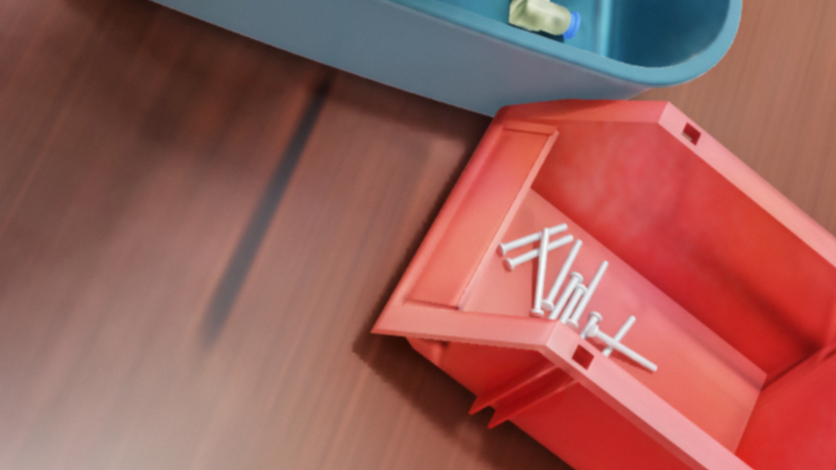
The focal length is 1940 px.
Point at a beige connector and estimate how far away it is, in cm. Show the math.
Position in the image: (551, 21)
Edge pixels: (511, 2), (578, 28)
Apparent span = √((578 - 511)² + (28 - 2)²) = 72 px
Actual span ≈ 2.6 cm
Distance from the camera = focal length · actual span / apparent span = 1940 · 2.6 / 72 = 70.1 cm
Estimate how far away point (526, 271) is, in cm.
67.8
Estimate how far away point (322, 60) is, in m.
0.659
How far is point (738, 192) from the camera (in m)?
0.655
